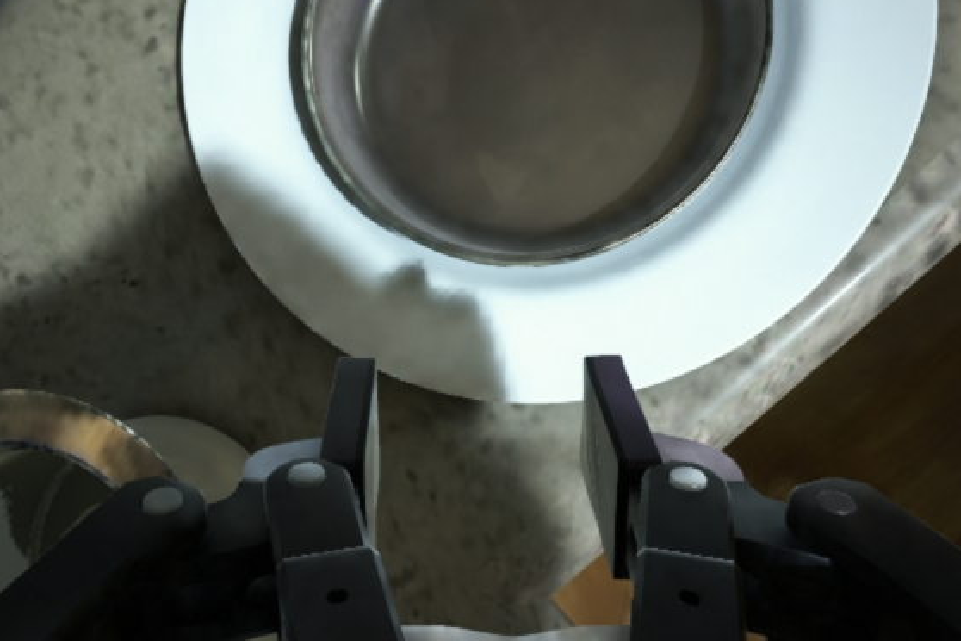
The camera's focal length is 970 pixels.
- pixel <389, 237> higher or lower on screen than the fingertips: higher
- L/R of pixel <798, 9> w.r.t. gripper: right
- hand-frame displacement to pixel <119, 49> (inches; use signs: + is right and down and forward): -4.7, -1.4, 7.3
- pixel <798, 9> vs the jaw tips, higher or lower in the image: higher
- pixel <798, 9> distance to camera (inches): 10.9
